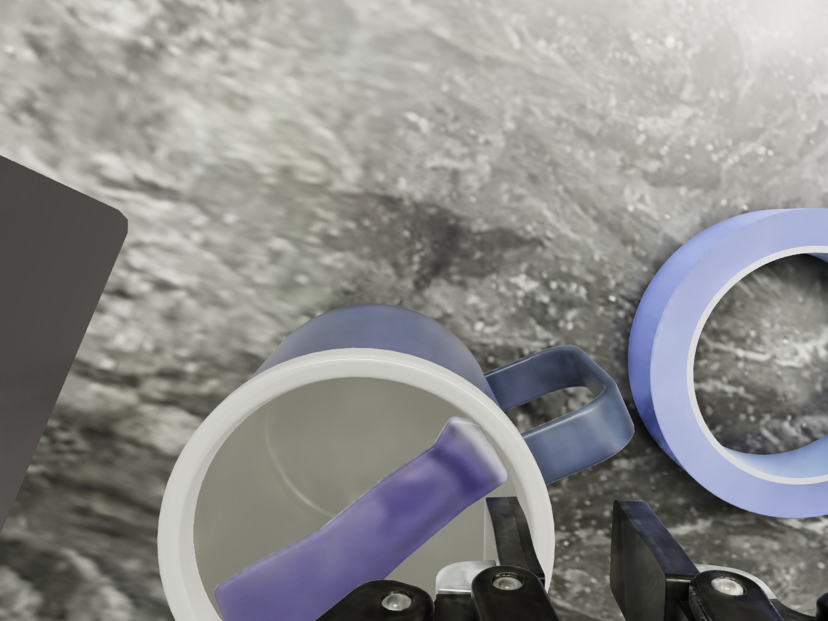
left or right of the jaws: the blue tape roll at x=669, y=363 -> Right
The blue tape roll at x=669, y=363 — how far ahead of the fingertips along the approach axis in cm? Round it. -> 8 centimeters
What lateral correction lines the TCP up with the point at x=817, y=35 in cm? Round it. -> 11 centimeters to the right
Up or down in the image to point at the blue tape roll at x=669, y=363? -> Up
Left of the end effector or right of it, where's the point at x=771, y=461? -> Right
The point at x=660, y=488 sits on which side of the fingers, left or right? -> Right
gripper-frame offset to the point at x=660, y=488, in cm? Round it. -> 6 centimeters to the right, then 3 centimeters down, then 11 centimeters forward
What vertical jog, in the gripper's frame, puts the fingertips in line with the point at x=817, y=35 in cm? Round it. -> 13 centimeters up
